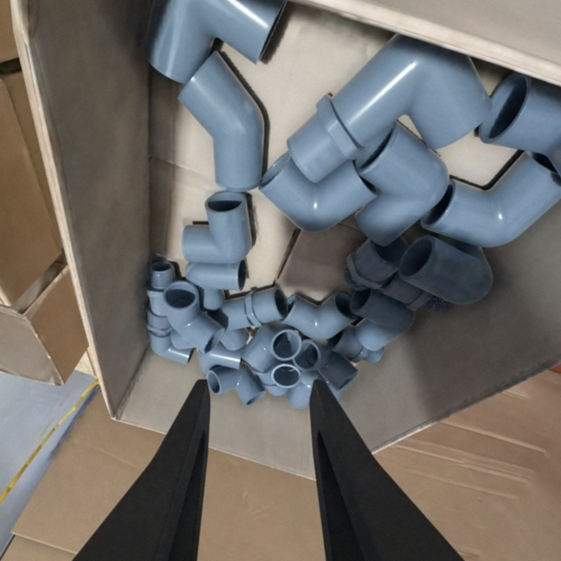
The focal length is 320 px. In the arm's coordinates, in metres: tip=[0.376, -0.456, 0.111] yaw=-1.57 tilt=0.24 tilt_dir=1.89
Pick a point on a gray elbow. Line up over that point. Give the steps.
Gray elbow: at (199, 245)
Where the gripper would land: (301, 219)
Error right in the picture ~ -0.065 m
Error up in the picture ~ -0.032 m
Picture right, in the arm's axes = (cos(yaw), sin(yaw)) = (cos(-1.57), sin(-1.57)) = (0.001, -1.000)
Picture up, in the arm's axes = (-sin(yaw), cos(yaw)) = (1.000, 0.001)
Move = error right * picture right + error up * picture up = -0.065 * (0.001, -1.000) + (-0.032) * (1.000, 0.001) = (-0.032, 0.065) m
Target = tip + move = (0.376, -0.456) + (-0.032, 0.065) = (0.344, -0.391) m
Length of the move = sqrt((-0.032)**2 + 0.065**2) = 0.072 m
Already lined up (within 0.02 m)? 0.072 >= 0.02, so no
